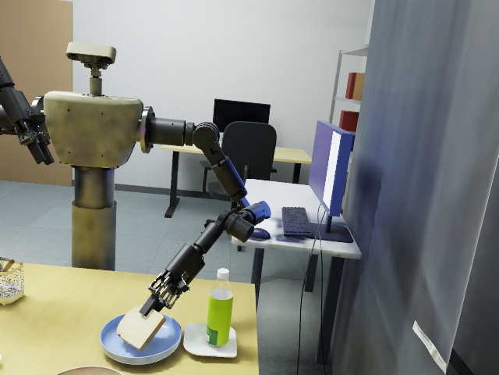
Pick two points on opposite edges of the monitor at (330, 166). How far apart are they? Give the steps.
Real size ≈ 53.9 cm
Edges: (330, 123), (331, 241)
Apparent size = sqrt((331 - 330)^2 + (241 - 123)^2) = 118 px
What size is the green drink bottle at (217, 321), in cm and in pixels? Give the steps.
Real size ≈ 19.1 cm
Edges: (215, 349), (222, 278)
Apparent size = sqrt((222 - 215)^2 + (349 - 278)^2) = 71 px
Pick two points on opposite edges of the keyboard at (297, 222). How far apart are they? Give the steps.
Real size ≈ 12.4 cm
Edges: (283, 222), (308, 222)
Apparent size = 308 - 283 = 25 px
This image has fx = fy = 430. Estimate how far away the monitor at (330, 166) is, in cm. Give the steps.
Depth = focal length * real size / apparent size = 430 * 53.9 / 118 = 196.4 cm
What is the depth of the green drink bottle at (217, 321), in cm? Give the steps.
Depth = focal length * real size / apparent size = 430 * 19.1 / 71 = 115.7 cm
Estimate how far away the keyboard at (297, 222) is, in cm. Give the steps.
Depth = focal length * real size / apparent size = 430 * 12.4 / 25 = 213.3 cm
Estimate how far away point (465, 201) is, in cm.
87.2
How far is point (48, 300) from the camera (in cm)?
127.9
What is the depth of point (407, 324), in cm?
126.7
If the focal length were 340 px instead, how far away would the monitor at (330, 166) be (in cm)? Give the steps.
Depth = focal length * real size / apparent size = 340 * 53.9 / 118 = 155.3 cm
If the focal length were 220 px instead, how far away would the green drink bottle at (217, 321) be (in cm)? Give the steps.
Depth = focal length * real size / apparent size = 220 * 19.1 / 71 = 59.2 cm
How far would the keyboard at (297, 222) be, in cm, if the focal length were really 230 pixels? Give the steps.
Depth = focal length * real size / apparent size = 230 * 12.4 / 25 = 114.1 cm
